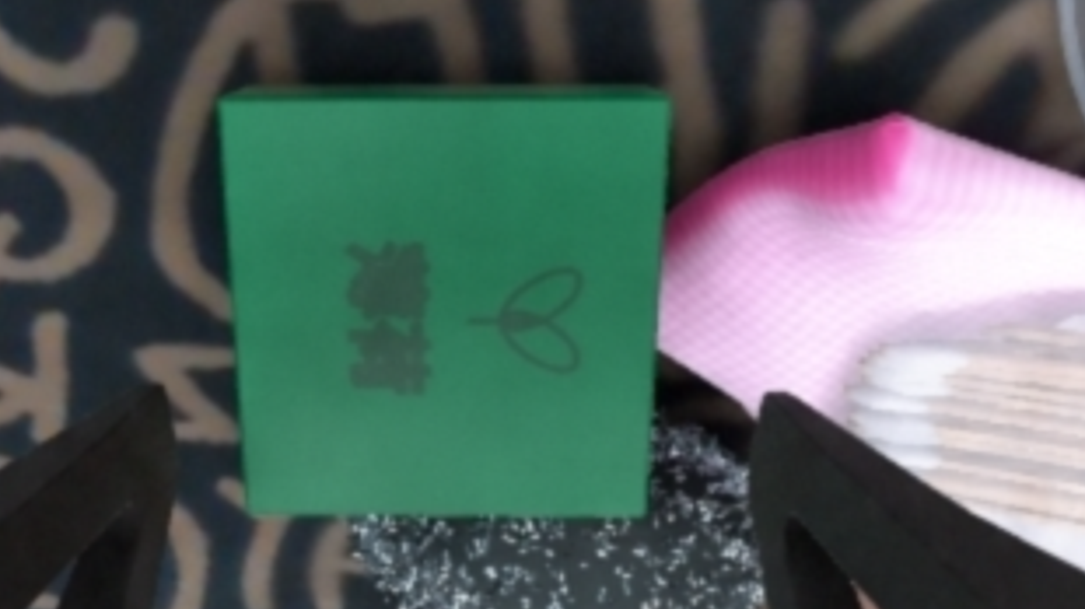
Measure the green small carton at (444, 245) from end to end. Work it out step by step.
Real size ≈ 6.1 cm
Opposite edges: (444, 84), (444, 514)
Apparent size = 514 - 84 = 430 px
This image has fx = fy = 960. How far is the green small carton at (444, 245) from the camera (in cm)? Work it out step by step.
Depth = focal length × real size / apparent size = 960 × 6.1 / 430 = 13.6 cm
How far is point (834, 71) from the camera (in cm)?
13.8
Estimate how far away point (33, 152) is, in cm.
14.8
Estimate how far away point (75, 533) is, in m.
0.092
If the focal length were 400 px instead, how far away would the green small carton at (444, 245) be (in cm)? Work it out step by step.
Depth = focal length × real size / apparent size = 400 × 6.1 / 430 = 5.7 cm
